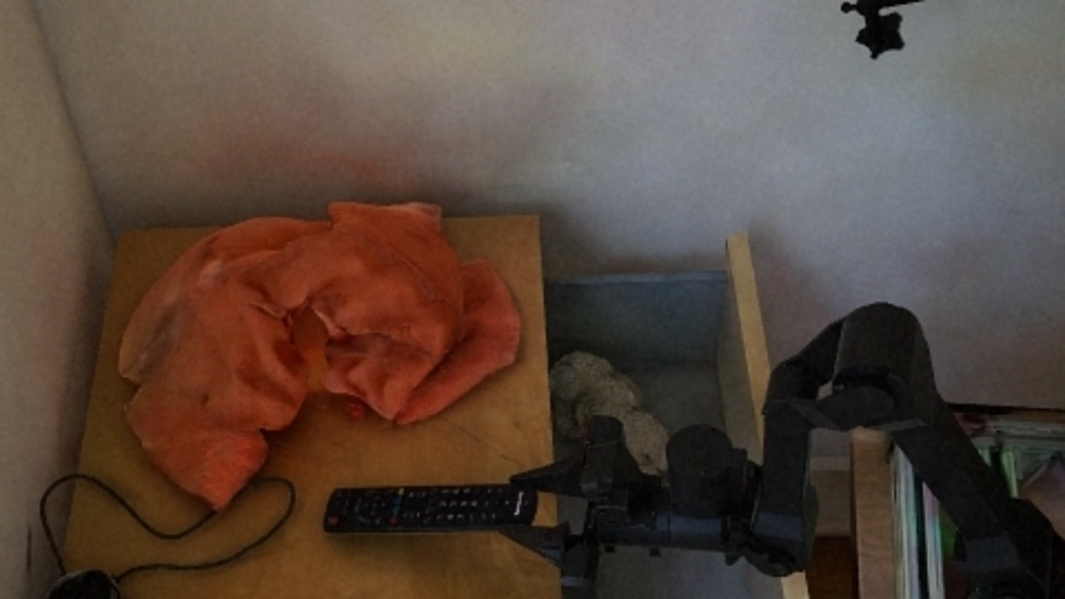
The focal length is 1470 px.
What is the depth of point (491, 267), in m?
1.61
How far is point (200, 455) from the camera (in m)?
1.44
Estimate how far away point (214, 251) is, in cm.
147.0
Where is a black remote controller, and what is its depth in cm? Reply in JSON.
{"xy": [449, 509], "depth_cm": 136.3}
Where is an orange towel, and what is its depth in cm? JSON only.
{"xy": [198, 320], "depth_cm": 143.8}
